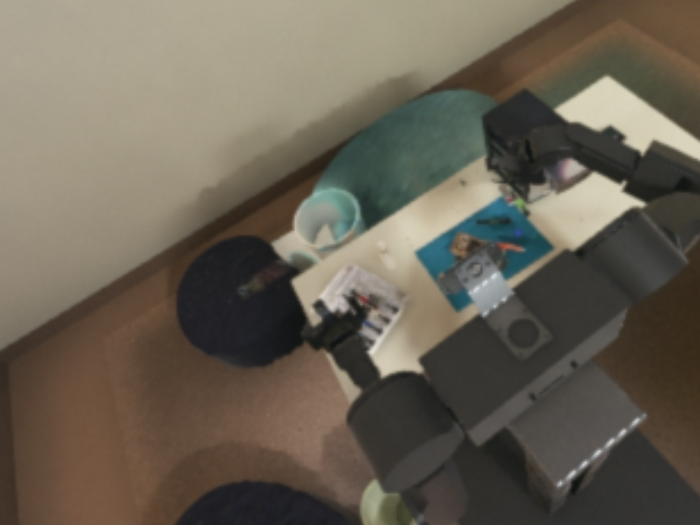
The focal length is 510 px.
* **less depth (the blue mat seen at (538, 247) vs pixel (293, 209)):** the blue mat seen at (538, 247)
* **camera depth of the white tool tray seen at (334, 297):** 4.9 ft
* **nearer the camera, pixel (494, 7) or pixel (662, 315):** pixel (662, 315)
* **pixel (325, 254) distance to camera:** 6.8 ft
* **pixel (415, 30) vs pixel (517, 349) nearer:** pixel (517, 349)
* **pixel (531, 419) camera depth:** 2.3 ft
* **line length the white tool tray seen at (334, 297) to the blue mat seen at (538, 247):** 1.9 ft
